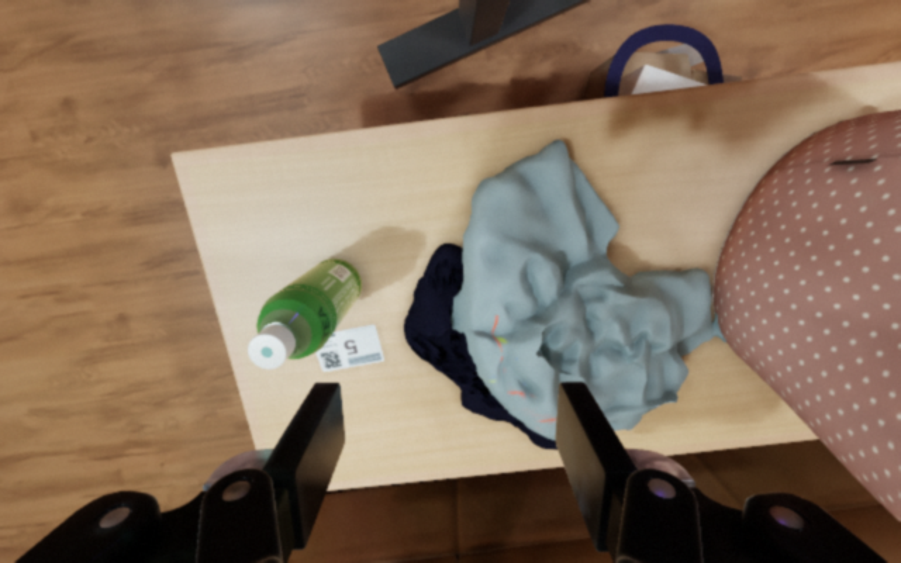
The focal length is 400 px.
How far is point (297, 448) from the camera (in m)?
0.089
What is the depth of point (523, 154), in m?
0.471
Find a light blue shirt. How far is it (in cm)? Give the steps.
Location: (541, 272)
Edges: (470, 217), (673, 402)
Size in pixels = √((673 - 470)² + (402 - 217)²) = 275 px
True size ≈ 32.4 cm
Depth = focal length × true size / size in pixels = 400 × 32.4 / 275 = 47.1 cm
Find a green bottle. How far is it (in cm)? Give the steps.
Location: (307, 308)
Edges: (290, 284), (334, 329)
Size in pixels = √((334 - 290)² + (329 - 284)²) = 63 px
True size ≈ 5.9 cm
Depth = focal length × true size / size in pixels = 400 × 5.9 / 63 = 37.5 cm
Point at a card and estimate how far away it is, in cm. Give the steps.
Location: (342, 346)
Edges: (345, 329), (352, 367)
Size in pixels = √((352 - 345)² + (367 - 329)²) = 39 px
True size ≈ 5.4 cm
Depth = focal length × true size / size in pixels = 400 × 5.4 / 39 = 55.4 cm
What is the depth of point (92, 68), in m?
0.846
